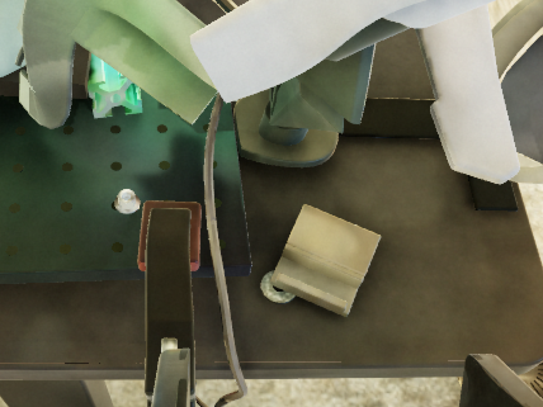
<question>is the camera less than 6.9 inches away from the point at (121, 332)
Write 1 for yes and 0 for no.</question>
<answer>0</answer>
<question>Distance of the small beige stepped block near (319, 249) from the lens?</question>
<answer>~13.4 inches.</answer>
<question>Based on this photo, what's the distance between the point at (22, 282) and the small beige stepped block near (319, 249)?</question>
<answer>~6.0 inches.</answer>
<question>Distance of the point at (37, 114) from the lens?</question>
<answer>~11.9 inches.</answer>
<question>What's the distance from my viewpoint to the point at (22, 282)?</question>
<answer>~12.9 inches.</answer>
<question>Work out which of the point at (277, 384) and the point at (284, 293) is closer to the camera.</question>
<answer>The point at (284, 293).</answer>
